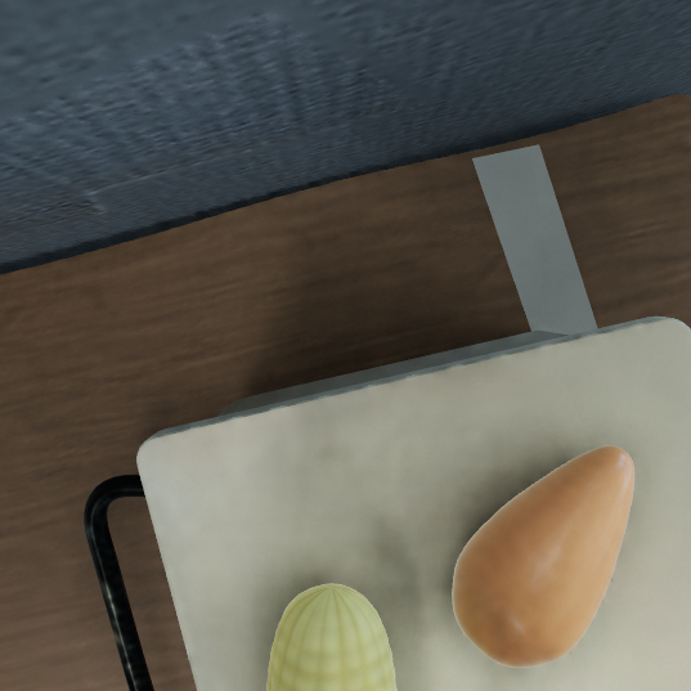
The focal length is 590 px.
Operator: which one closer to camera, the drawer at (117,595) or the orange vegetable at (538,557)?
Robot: the orange vegetable
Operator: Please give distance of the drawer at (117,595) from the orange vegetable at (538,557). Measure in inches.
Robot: 6.5 in
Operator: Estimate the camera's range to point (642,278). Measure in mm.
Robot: 252 mm
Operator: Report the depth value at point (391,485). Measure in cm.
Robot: 15.5 cm
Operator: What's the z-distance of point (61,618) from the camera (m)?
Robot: 0.265 m
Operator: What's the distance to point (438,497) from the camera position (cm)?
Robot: 15.5 cm
